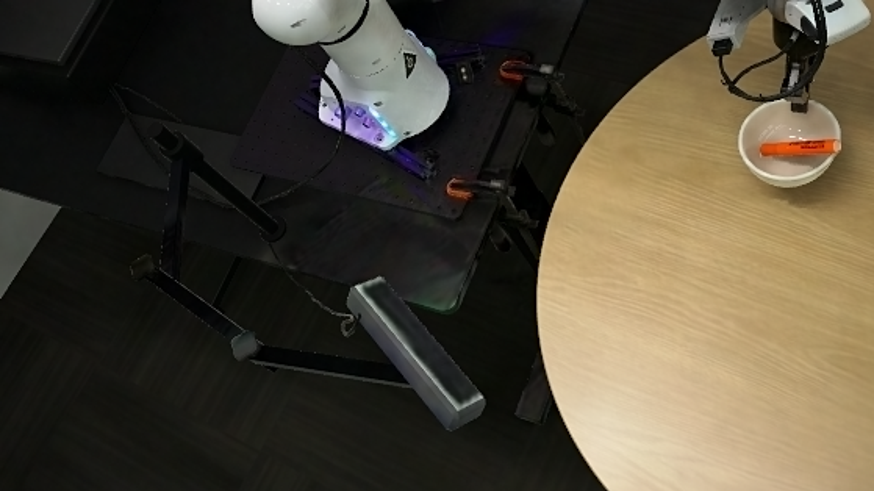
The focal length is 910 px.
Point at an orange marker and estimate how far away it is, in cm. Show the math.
Location: (790, 149)
Edges: (777, 149), (840, 145)
Span in the image = √((840 − 777)² + (149 − 145)²) = 63 px
Actual span ≈ 8.8 cm
Distance = focal length × actual span / span in the image = 910 × 8.8 / 63 = 127.1 cm
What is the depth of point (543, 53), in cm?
145.8
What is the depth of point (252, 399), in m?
2.30
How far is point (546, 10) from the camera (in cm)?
149.1
